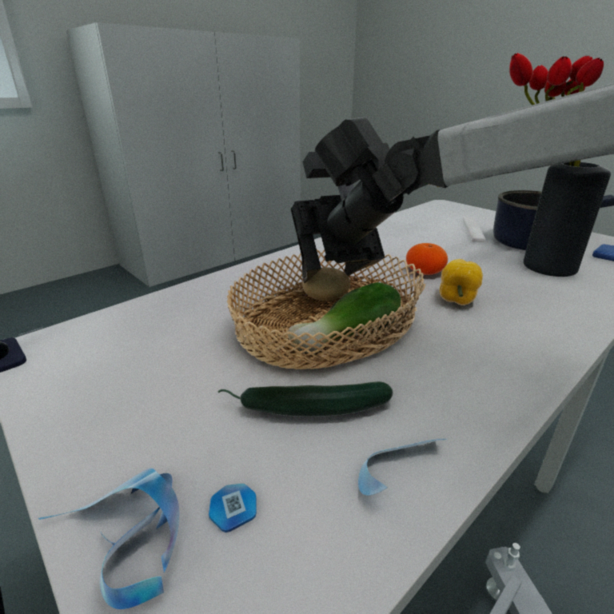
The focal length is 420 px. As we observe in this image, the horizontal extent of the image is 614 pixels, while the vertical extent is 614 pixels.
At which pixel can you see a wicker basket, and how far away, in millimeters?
(277, 312), 649 millimeters

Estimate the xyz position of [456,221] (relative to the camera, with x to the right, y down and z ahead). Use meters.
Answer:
(0.392, -0.223, 1.092)

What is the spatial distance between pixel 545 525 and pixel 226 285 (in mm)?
1098

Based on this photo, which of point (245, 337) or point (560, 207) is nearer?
point (245, 337)

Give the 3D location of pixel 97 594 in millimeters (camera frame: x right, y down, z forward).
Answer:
(-151, 207, 300)

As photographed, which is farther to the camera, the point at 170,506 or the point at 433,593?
the point at 433,593

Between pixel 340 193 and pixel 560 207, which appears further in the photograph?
pixel 560 207

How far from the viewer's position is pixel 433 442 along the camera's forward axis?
426 millimetres

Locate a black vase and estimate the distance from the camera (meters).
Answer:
[564, 242], 0.752 meters

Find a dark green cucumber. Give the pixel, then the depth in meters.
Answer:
[301, 396], 0.444 meters

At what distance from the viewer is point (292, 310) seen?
651 mm

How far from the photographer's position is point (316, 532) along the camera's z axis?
341 millimetres

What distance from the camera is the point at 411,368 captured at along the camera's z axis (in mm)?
537

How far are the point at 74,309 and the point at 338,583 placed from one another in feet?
7.554

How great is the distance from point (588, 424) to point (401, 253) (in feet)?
3.697

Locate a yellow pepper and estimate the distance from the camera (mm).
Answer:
[464,273], 651 mm

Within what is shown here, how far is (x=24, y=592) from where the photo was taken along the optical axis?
3.274ft

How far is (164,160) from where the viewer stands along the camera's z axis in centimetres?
226.1

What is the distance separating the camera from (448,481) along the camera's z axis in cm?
38.5

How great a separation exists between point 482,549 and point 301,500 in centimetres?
97.3

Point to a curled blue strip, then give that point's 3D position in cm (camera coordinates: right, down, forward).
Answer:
[163, 495], at (-11.2, 14.7, 32.7)

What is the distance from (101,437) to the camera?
1.417 feet
